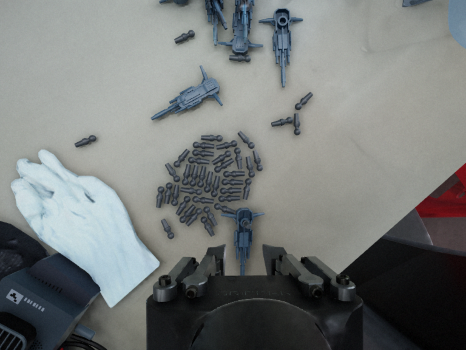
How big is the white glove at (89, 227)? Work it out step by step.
Physical size: about 18.3 cm
Edges: (19, 159), (143, 279)
Apparent size = sqrt((143 - 19)^2 + (279 - 159)^2) = 173 px
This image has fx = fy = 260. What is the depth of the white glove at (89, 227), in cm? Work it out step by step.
Depth = focal length * physical size / apparent size = 260 * 18.3 / 173 = 27.5 cm
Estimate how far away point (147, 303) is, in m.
0.108
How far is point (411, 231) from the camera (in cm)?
73.1
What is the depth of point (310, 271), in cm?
14.0
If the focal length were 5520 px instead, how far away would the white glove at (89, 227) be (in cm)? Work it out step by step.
Depth = focal length * physical size / apparent size = 5520 * 18.3 / 173 = 583.9 cm
